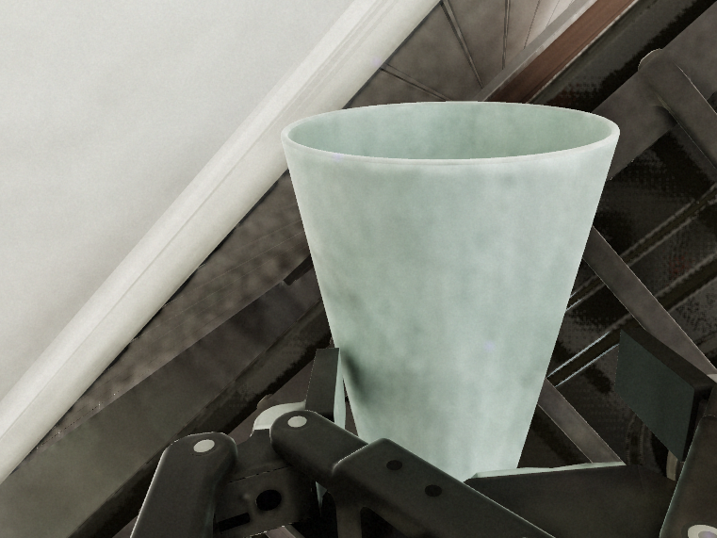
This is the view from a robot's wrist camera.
<question>Give the depth of the light teal cup @ (x=477, y=326) relative to the camera.
A. 0.219 m
B. 0.656 m
C. 0.379 m
D. 0.126 m</question>
<answer>D</answer>
<question>Is the spot at pixel (x=521, y=169) further back in the scene than the spot at pixel (x=61, y=230)?
A. Yes
B. No</question>
<answer>B</answer>
<question>How far from the camera would you say the spot at pixel (x=156, y=322) is?
A. 0.413 m
B. 0.217 m</question>
<answer>A</answer>
<question>Okay, how far behind the spot at pixel (x=431, y=203) does the spot at pixel (x=334, y=316) sit?
A. 0.081 m
B. 0.038 m
C. 0.018 m</question>
<answer>B</answer>
<question>please estimate depth for the spot at pixel (x=10, y=136)
A. 0.069 m
B. 0.345 m
C. 0.202 m
D. 0.118 m</question>
<answer>D</answer>
<question>What is the depth value of the spot at pixel (x=105, y=100)?
A. 0.203 m
B. 0.133 m</question>
<answer>B</answer>
